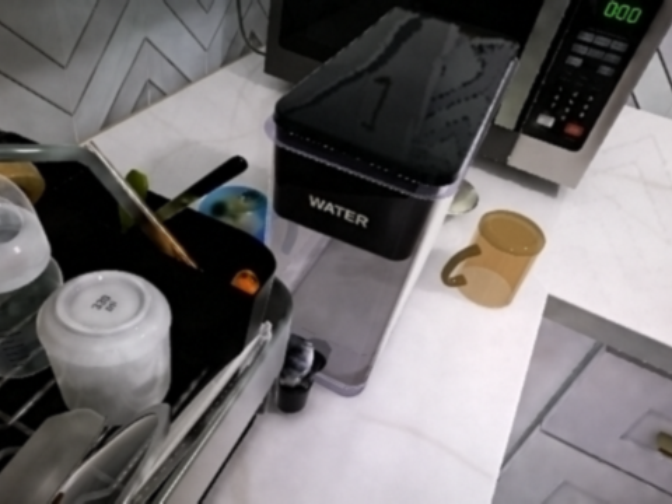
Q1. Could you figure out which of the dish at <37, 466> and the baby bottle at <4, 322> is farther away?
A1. baby bottle

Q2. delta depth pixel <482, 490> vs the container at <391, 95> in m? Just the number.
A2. 0.072

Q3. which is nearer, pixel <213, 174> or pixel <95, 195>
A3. pixel <213, 174>

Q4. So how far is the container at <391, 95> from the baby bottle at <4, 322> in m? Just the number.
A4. 0.304

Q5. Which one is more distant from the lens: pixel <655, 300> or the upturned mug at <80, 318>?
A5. pixel <655, 300>

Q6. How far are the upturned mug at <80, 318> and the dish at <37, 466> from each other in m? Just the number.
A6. 0.097

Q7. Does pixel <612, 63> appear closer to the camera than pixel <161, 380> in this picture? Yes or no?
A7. no

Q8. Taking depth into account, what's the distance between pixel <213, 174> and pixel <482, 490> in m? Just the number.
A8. 0.338

